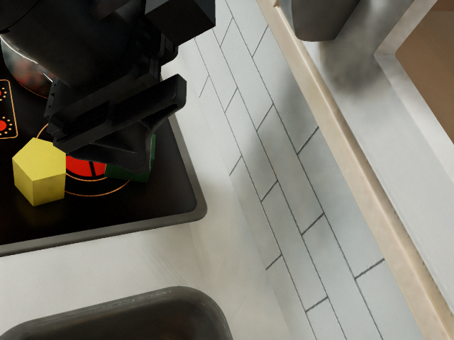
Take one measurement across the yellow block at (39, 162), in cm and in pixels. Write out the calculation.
Real span: about 5.4 cm
Edge pixels: (39, 138), (39, 204)
Apparent span = 204 - 138 = 66 px
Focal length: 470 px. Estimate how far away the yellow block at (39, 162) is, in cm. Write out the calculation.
Depth = focal length * real span / apparent span = 470 * 5.4 / 66 = 38.5 cm
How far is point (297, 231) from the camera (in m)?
0.365
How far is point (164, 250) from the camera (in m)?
0.401
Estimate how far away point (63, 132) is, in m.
0.311
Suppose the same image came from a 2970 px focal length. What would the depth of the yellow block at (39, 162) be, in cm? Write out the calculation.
Depth = focal length * real span / apparent span = 2970 * 5.4 / 66 = 243.0 cm
